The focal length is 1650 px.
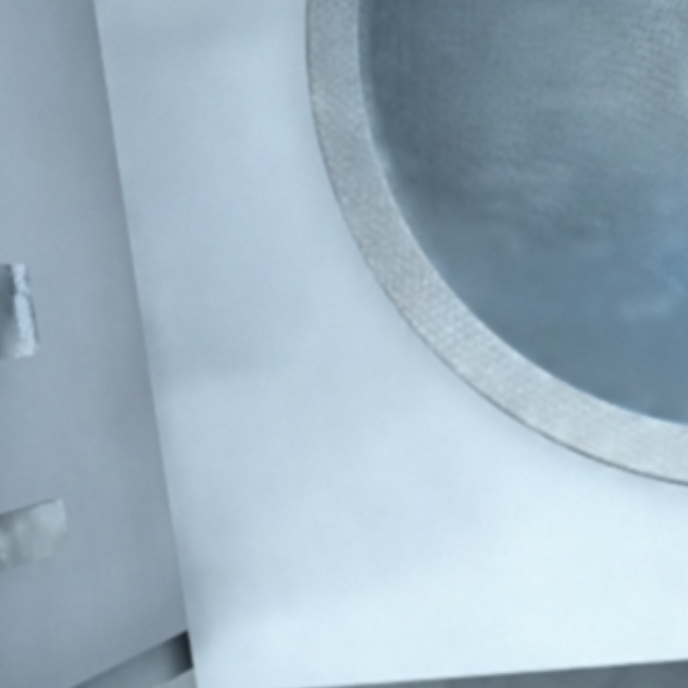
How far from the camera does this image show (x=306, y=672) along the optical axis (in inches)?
12.43

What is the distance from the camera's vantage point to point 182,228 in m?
0.319

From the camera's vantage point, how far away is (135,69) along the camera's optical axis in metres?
0.321

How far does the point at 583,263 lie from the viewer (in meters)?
0.328

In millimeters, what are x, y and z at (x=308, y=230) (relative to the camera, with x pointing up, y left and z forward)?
(21, 7, 310)

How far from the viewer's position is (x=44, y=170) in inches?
11.73

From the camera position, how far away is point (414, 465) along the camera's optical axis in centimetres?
30.6

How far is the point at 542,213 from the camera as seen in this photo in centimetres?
33.1

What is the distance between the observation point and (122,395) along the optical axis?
0.313 meters

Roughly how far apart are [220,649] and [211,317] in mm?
64

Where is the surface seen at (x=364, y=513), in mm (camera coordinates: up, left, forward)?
(-32, -4, 310)

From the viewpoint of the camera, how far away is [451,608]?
12.00 inches

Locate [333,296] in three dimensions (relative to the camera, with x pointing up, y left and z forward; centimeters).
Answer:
(0.9, 0.2, 30.9)
